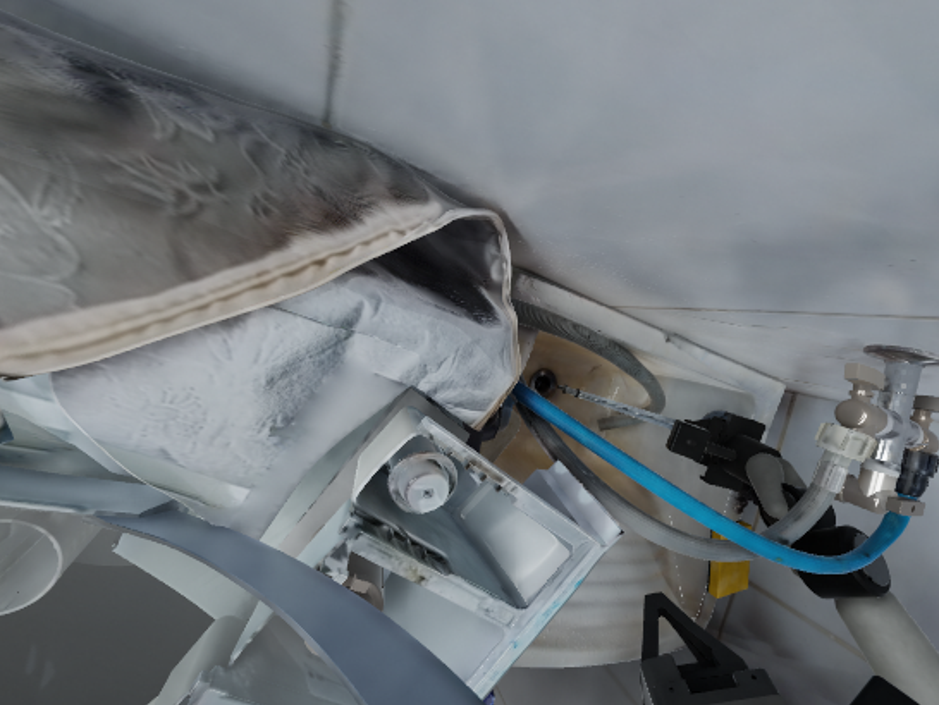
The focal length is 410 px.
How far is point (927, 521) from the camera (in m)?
0.583
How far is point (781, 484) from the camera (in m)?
0.481
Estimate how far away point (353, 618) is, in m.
0.156
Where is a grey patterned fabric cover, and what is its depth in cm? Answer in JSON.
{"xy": [214, 258], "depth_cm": 17.8}
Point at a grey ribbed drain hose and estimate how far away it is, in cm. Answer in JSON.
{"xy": [544, 322], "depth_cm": 46.2}
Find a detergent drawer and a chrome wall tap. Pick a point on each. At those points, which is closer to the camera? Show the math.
Detergent drawer: at (513, 542), depth ≈ 25.2 cm
Chrome wall tap: at (895, 396), depth ≈ 34.0 cm
Depths: 25.2 < 34.0
Answer: detergent drawer
